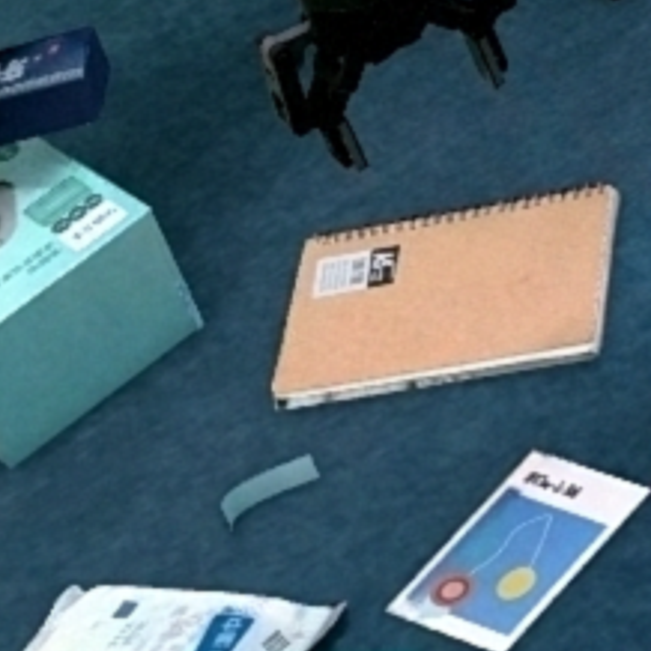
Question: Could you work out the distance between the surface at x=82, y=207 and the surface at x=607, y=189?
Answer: 1.1 feet

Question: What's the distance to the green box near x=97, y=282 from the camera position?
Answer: 11.3 feet

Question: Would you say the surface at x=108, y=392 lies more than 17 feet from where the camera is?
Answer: No

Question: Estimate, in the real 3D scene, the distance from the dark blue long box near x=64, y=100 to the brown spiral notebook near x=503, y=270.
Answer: 1.0 feet

